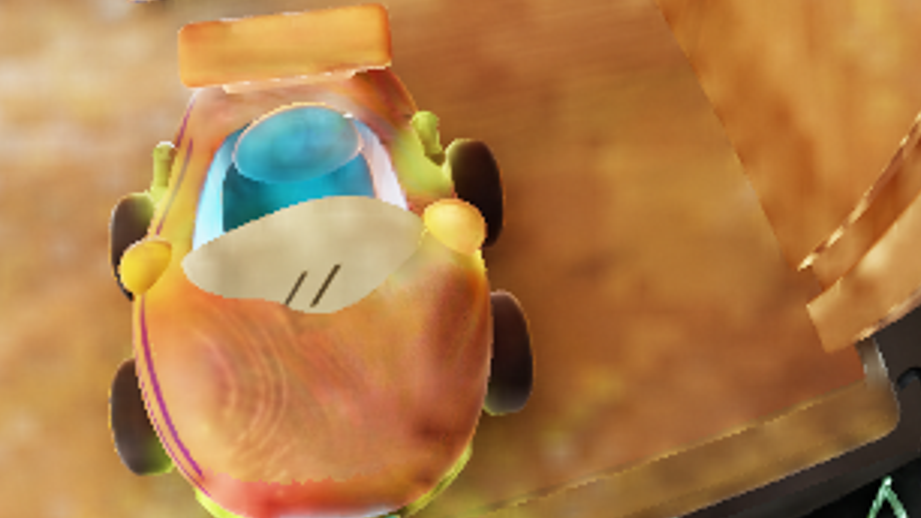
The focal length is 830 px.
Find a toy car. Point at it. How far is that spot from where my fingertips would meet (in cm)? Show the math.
Where the fingertips would meet: pixel (315, 511), depth ~ 11.6 cm
Toy car: pixel (314, 429), depth ~ 14.6 cm
Forward = object depth - fingertip depth = 14.6 - 11.6 = 3.0 cm
Right of the fingertips ~ -0.2 cm
Down from the fingertips ~ -0.7 cm
Distance = sqrt(forward**2 + right**2 + down**2) = sqrt(3.0**2 + (-0.2)**2 + (-0.7)**2) = 3.1 cm
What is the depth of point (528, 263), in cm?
22.1
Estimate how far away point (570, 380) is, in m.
0.209
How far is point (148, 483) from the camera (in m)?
0.200
